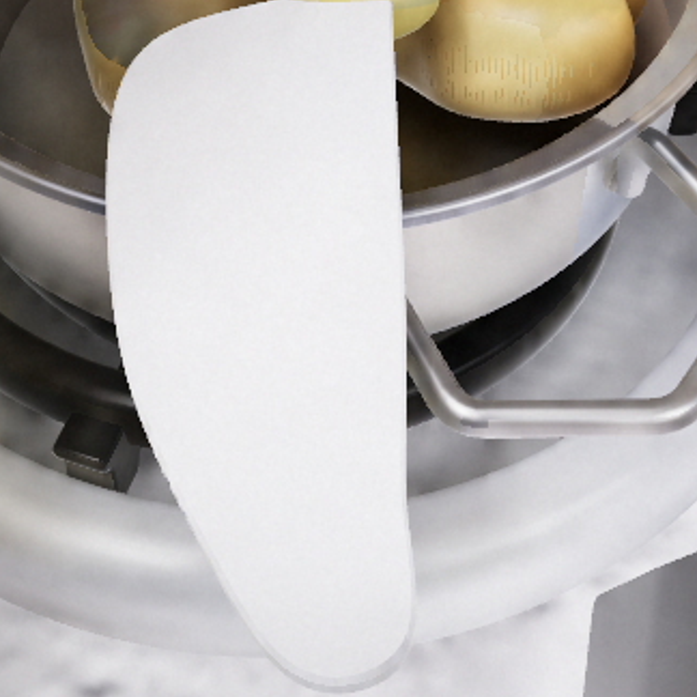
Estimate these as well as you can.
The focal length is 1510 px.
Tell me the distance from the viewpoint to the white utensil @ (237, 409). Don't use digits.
One hundred thirteen millimetres.
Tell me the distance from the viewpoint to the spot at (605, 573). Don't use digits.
One hundred sixty-six millimetres.
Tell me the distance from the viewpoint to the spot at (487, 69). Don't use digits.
One hundred sixty-three millimetres.
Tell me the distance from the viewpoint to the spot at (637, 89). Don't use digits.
One hundred forty-four millimetres.
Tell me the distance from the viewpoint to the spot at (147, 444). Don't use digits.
One hundred fifty-nine millimetres.
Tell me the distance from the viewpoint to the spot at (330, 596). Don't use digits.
One hundred two millimetres.
